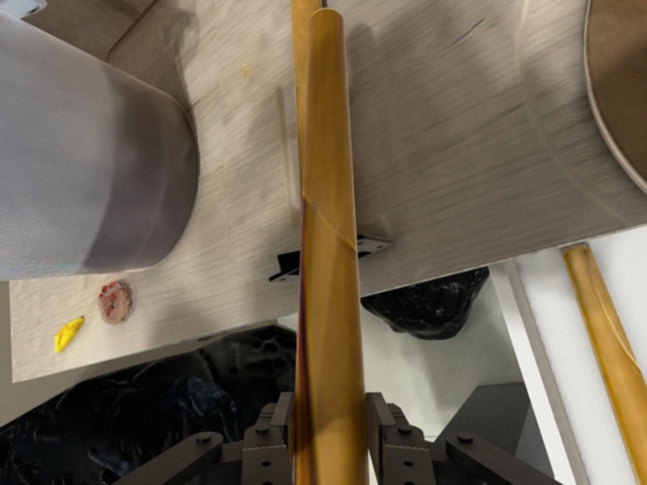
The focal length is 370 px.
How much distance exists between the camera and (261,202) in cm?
34.7

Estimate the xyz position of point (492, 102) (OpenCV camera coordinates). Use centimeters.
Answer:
(11.0, -9.1, 23.7)

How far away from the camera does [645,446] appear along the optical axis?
0.28 meters

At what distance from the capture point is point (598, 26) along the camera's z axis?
19.7cm

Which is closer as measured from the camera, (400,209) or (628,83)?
(628,83)

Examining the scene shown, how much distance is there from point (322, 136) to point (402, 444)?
5.84 inches

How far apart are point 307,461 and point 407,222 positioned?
0.17m

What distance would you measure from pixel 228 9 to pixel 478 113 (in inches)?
11.85

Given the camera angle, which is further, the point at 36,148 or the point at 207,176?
the point at 207,176

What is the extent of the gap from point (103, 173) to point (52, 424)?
762 millimetres

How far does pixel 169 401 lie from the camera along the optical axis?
2.717ft

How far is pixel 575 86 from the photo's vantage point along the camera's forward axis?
0.21 m

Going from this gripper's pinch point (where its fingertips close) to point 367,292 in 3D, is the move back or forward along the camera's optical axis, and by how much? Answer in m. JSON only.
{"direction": "forward", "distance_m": 0.119}

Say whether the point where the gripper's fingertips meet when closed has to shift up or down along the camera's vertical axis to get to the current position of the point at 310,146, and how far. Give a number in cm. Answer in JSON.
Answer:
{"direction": "up", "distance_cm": 13.0}

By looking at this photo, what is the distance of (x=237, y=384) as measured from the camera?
982 millimetres

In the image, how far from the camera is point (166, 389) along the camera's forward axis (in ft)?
2.77

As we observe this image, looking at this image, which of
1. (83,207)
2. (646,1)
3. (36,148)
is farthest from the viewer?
(83,207)

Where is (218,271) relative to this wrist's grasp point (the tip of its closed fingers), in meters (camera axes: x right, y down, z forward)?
(-0.112, -0.048, 0.215)

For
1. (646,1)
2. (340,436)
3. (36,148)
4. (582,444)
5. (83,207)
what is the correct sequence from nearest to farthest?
(340,436), (646,1), (36,148), (83,207), (582,444)

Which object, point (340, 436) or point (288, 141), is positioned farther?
point (288, 141)

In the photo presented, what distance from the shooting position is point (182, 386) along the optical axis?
2.860ft

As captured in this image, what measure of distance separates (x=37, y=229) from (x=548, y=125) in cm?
37.5

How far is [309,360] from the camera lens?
0.16 meters

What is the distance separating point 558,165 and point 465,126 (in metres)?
0.06

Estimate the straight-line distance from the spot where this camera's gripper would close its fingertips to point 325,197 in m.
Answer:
0.10

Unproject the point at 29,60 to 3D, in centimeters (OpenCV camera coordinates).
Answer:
(-22.2, -13.8, 27.6)

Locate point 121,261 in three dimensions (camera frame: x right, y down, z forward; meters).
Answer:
(-0.211, 0.020, 0.383)
